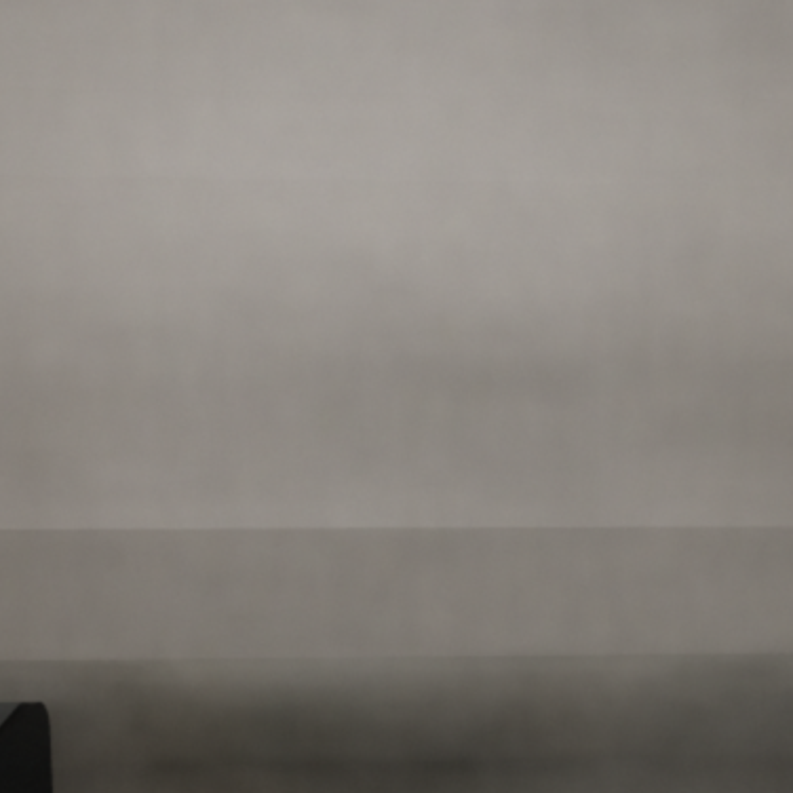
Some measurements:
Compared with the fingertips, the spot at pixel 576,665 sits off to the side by 2 cm to the right.
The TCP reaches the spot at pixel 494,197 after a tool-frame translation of 1 cm to the right, 7 cm up and 2 cm forward.
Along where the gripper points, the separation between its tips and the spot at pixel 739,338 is 2 cm.
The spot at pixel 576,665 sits 16 cm from the camera.
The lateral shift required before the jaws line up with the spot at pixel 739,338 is 4 cm to the right.
